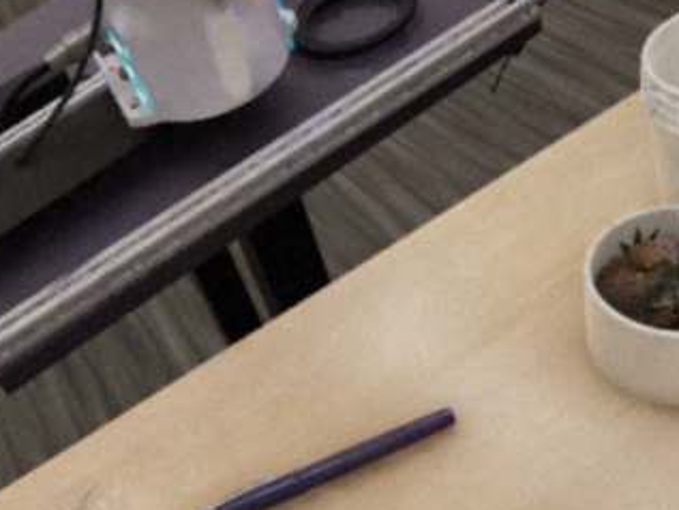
foreground pick, point <206, 159> vs point <468, 481> ... Point <468, 481>
nearer the camera, point <375, 324> or point <635, 63> ... Point <375, 324>
measured depth of point <206, 384> ... 487 mm
measured distance point <206, 384> to point <206, 159> ... 351 mm
point <71, 50> distance to camera ... 744 mm
point <635, 63> / point <71, 50> distance ... 1748 mm
